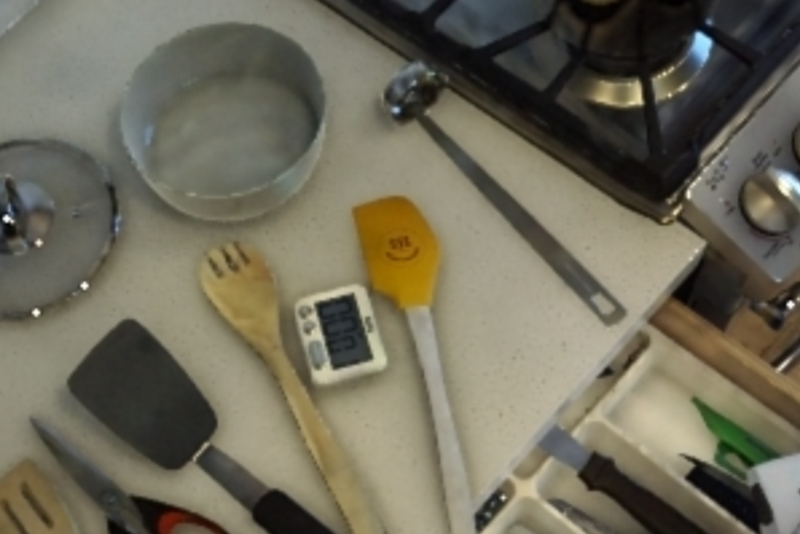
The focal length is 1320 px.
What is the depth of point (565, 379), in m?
1.046
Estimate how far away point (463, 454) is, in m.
1.033
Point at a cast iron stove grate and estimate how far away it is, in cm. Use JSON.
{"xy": [645, 173], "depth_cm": 106.6}
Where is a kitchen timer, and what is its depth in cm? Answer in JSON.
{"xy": [326, 342], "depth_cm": 107.0}
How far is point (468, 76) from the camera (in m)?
1.161
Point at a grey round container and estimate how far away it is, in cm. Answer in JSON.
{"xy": [259, 103], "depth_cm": 118.6}
